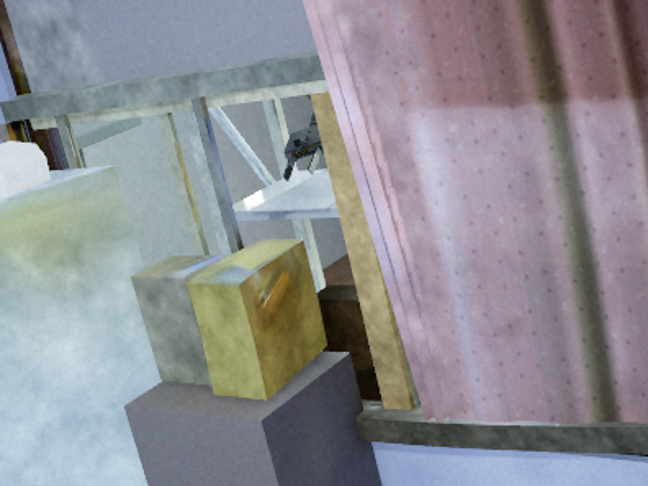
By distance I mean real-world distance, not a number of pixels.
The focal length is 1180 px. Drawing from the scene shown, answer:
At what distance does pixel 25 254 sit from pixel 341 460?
3.256 ft

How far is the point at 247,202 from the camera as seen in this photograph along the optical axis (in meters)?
3.653

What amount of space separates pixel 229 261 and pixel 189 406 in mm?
393

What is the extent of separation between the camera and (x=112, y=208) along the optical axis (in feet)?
10.379

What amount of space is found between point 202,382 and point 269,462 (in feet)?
1.219

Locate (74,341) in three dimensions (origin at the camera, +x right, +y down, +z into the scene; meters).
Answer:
(-0.673, 0.265, 3.164)

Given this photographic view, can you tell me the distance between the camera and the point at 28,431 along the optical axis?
10.293ft

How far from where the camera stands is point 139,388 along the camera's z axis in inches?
128.83

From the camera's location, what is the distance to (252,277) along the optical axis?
2952 mm

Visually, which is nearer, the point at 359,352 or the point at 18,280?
the point at 18,280

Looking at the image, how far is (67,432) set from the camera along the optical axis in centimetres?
319.0

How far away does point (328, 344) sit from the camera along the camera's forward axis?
11.088 feet

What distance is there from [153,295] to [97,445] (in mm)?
453

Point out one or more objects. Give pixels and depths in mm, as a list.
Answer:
- yellowish-brown box [247,292]: 2929 mm
- white carton [2,169]: 3050 mm

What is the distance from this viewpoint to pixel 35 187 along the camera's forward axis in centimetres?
311.7

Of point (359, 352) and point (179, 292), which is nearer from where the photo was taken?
point (179, 292)

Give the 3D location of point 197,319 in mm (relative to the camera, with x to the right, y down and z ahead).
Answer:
(-327, 199, 3039)
